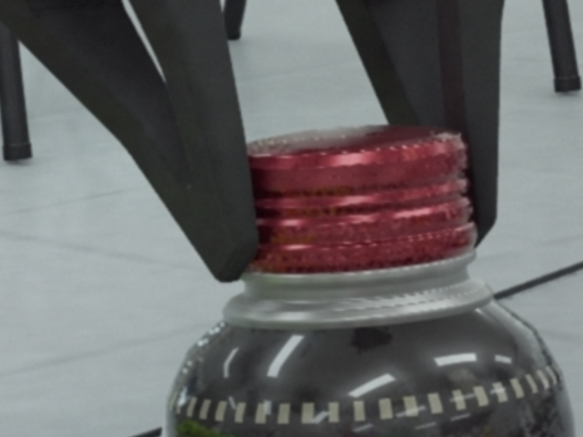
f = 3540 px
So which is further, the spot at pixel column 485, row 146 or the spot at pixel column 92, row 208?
the spot at pixel column 92, row 208
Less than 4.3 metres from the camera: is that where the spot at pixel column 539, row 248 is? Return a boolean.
true
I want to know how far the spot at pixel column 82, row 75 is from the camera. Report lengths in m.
0.573 metres
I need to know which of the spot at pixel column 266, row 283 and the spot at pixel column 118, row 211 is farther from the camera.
the spot at pixel column 118, row 211
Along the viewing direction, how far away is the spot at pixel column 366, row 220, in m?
0.540 metres
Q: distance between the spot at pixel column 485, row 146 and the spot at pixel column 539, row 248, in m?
1.748 metres
